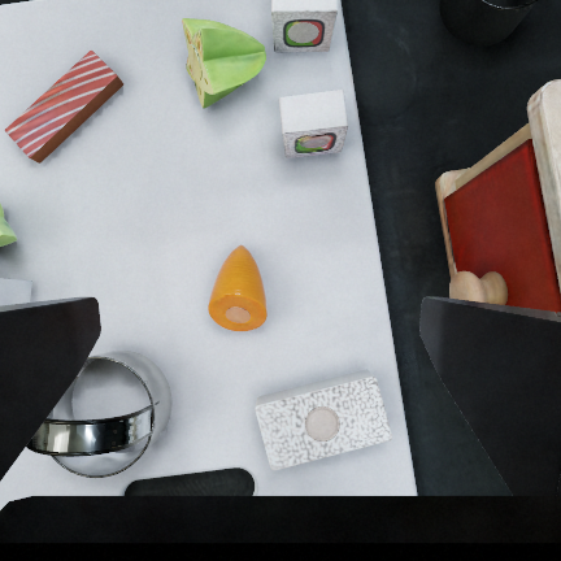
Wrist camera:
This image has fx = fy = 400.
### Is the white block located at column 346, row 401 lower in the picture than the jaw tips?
Yes.

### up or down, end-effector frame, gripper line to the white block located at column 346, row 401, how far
It's 3.3 inches down.

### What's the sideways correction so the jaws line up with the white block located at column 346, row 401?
That's 1.7 inches right.

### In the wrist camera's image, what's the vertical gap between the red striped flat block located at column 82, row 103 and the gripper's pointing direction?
Should be 3.3 inches up.

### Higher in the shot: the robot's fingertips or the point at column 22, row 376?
In the shot, the robot's fingertips appear higher than the point at column 22, row 376.

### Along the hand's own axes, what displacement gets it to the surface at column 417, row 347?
3.6 inches right, 2.5 inches down and 5.3 inches forward.

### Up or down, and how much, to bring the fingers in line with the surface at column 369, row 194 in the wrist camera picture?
Shift 1.2 inches up to line up.

